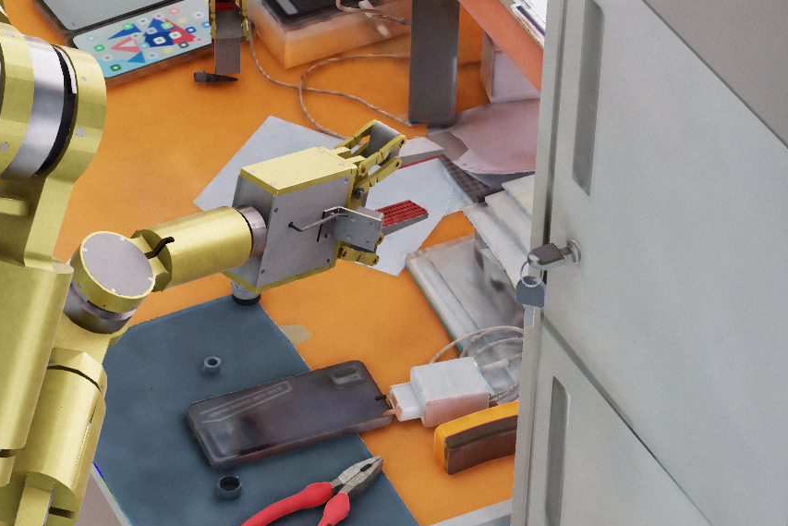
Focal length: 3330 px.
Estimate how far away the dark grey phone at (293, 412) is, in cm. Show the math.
Actual size ≈ 16.3 cm
Endpoints: (197, 438), (380, 389)
Apparent size = sqrt((380 - 197)^2 + (438 - 389)^2) = 189 px
Depth = focal length * actual size / apparent size = 3330 * 16.3 / 189 = 287.2 cm
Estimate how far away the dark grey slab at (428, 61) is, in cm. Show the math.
Actual size ≈ 4.3 cm
Endpoints: (409, 61), (457, 62)
Apparent size = sqrt((457 - 409)^2 + (62 - 61)^2) = 48 px
Depth = focal length * actual size / apparent size = 3330 * 4.3 / 48 = 298.3 cm
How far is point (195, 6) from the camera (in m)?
3.213
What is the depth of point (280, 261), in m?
2.573
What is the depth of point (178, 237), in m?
2.479
